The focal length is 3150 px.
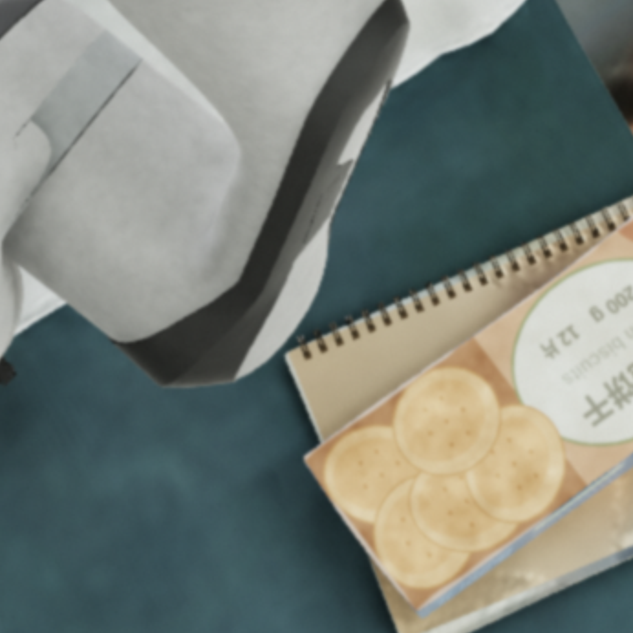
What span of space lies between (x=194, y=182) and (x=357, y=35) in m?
0.164

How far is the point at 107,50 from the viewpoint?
1.238 meters

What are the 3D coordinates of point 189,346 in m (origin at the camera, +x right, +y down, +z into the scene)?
(-0.050, 0.012, 1.230)

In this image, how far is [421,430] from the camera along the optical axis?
4.777 ft

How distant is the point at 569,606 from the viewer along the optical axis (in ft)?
4.921

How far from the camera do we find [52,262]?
123.6 centimetres

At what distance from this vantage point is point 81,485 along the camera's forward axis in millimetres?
1521

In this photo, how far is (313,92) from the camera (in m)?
1.081

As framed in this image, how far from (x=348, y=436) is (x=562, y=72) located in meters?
0.221

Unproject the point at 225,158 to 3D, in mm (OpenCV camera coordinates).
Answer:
(-35, -62, 1236)

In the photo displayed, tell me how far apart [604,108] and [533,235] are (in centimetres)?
7.1

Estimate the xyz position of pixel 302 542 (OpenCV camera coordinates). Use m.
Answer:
(-0.007, 0.108, 1.511)

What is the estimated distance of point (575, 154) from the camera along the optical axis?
153.5 centimetres

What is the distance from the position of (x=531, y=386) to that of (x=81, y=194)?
1.035 feet

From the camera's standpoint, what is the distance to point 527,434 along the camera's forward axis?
145.3cm

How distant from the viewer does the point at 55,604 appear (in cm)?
151.2
